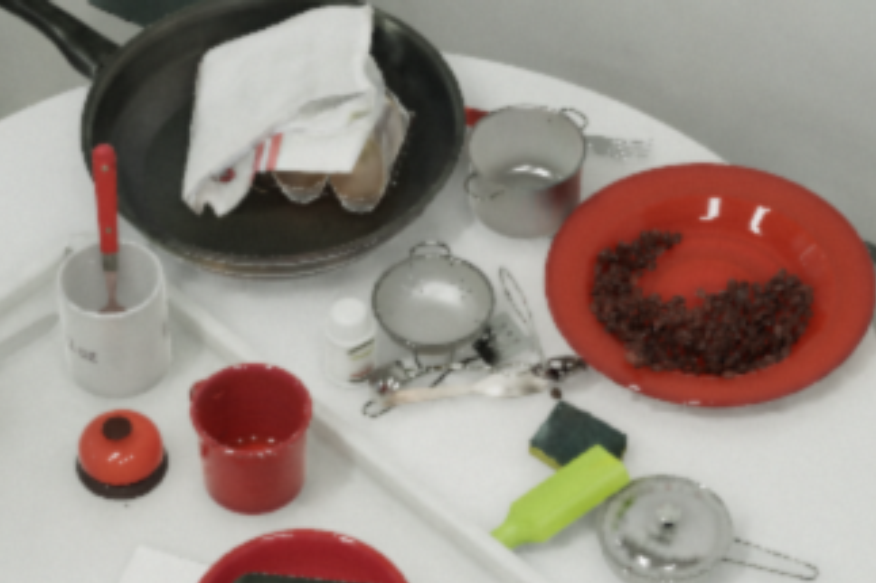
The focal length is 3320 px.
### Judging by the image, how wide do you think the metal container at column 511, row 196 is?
0.09m

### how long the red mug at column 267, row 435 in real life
0.11m

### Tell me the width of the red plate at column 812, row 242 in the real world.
0.26m

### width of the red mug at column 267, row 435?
0.08m

